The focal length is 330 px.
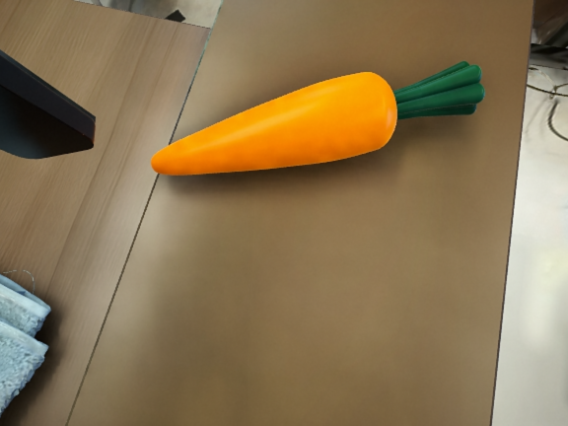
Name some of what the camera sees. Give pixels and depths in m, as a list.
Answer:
- orange toy carrot (259,137): 0.118 m

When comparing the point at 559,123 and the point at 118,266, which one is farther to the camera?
the point at 559,123

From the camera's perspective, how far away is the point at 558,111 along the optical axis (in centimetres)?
109.3

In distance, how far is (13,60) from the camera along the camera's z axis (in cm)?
5.9

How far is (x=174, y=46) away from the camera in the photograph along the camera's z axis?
30.8 centimetres

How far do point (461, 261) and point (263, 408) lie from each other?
9.5 centimetres

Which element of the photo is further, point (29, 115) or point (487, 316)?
point (487, 316)

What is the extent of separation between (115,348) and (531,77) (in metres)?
1.413

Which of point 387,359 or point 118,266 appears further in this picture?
point 118,266

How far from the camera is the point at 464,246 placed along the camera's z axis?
137mm

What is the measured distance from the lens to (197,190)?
13.8cm

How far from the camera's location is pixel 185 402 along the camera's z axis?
0.390ft

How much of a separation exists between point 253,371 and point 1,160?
30.1cm

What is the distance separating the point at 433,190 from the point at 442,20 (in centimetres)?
8.7

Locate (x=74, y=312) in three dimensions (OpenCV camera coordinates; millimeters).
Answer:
(-162, 77, 248)

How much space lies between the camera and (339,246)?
135 mm

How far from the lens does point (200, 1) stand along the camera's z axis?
46.69 inches

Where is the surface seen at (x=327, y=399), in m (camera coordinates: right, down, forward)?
(0.016, 0.068, 0.121)
